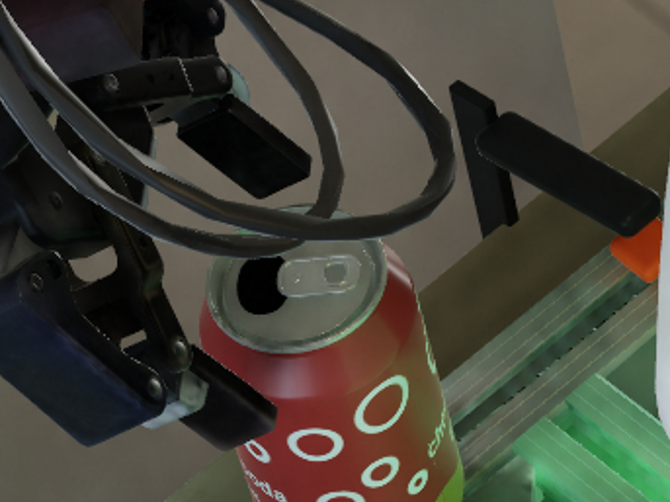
Any idea how far the spot at column 303, row 157 is from the spot at column 252, row 73, in meters? A rough figure will do. Reply in plain English. The 3D distance between the spot at column 303, row 157 and the spot at column 252, row 73 comes to 0.8m.
How far off is the spot at column 252, row 73 from whoever took this picture, in meters? A rough figure will do. Reply in plain English. The z-distance from the camera to the spot at column 252, row 73 is 2.0m.
What's the range from the camera to the spot at column 585, row 325, in meters? A rough figure will do. Reply in plain English. The camera depth at the spot at column 585, row 325 is 1.3m.
which one is more distant the spot at column 8, row 122 or the spot at column 233, row 452
Reply in plain English. As for the spot at column 8, row 122 and the spot at column 233, row 452, the farther away is the spot at column 233, row 452.
